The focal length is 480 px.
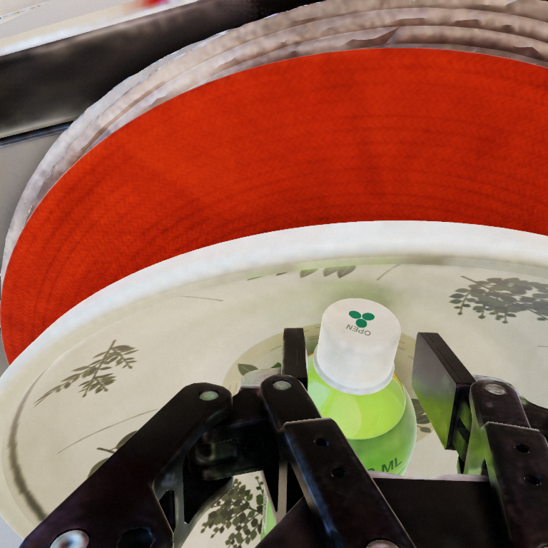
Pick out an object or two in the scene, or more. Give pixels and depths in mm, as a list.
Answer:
- white bottle cap [362, 354]: 169 mm

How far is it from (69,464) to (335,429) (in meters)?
0.198

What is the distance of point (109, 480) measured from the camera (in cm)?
8.9

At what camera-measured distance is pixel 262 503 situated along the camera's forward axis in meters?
0.323

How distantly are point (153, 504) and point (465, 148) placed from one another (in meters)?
0.151

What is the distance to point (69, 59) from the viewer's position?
0.175m

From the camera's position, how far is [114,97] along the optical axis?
17.4 centimetres

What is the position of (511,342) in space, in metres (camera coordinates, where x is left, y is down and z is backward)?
(-0.111, 0.032, -0.222)

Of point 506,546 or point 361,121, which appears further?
point 361,121

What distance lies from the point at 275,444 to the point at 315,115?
0.353ft

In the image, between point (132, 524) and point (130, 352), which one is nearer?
point (132, 524)

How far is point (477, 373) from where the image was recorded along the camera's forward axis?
24.2 cm

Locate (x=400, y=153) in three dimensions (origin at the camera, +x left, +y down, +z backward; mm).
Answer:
(-46, -43, -172)

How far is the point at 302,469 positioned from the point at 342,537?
1.7 centimetres

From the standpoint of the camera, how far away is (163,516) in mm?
81

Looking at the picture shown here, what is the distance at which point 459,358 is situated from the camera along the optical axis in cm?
23.6

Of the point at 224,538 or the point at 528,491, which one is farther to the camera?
the point at 224,538

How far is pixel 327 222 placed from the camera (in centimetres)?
19.3
